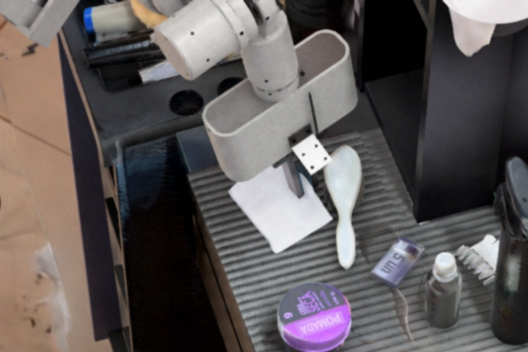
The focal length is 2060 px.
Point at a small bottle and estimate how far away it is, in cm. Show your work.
Pixel: (436, 302)
Opposite edges: (425, 297), (460, 300)
Size in pixels = √((460 - 425)² + (300 - 297)²) = 35 px
Physical size ≈ 3.5 cm
Distance from the camera = focal length · physical size / size in pixels = 2060 · 3.5 / 35 = 206.0 cm
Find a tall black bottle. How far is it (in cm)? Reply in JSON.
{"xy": [518, 316], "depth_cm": 203.8}
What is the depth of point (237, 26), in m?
1.88
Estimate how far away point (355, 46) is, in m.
2.35
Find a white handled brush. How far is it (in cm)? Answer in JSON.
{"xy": [341, 174], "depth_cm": 218.3}
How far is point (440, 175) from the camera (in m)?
2.12
